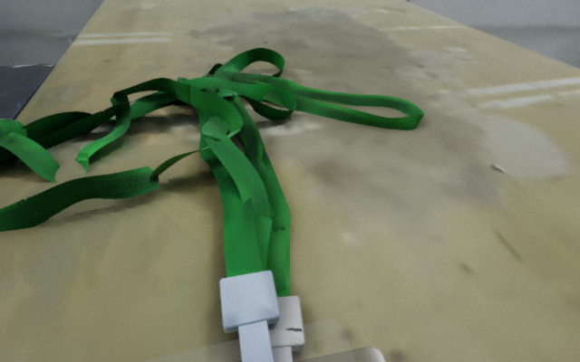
If I'm looking through this camera, how far away is the surface at (405, 275)? Give it in m. Tell me briefly.
About 0.139 meters.
If I'm looking through this camera, how far away is the surface at (459, 354)? Give it in m. Tell me briefly.
About 0.114 meters.
If I'm looking through this camera, how far away is the surface at (32, 264)? Give it in m. Tell me briefly.
About 0.133 meters.
If I'm looking through this camera, how far away is the surface at (554, 273)? Give it in m. Tell me briefly.
About 0.144 meters.
If I'm looking through this camera, how far away is the surface at (229, 215)? Give it in m. Tell me briefly.
About 0.144 meters.
If I'm looking through this camera, how far away is the surface at (320, 343)? Give it in m. Tell me briefly.
About 0.115 meters.
Work out how far the surface at (269, 351) is from the camera's viewpoint. Give it in m. Answer in a sentence.
It's about 0.101 meters away.
Estimate the distance that separates the surface at (320, 343) and the surface at (405, 275). Give it in m. Tell me briefly.
Best guess: 0.052 meters.
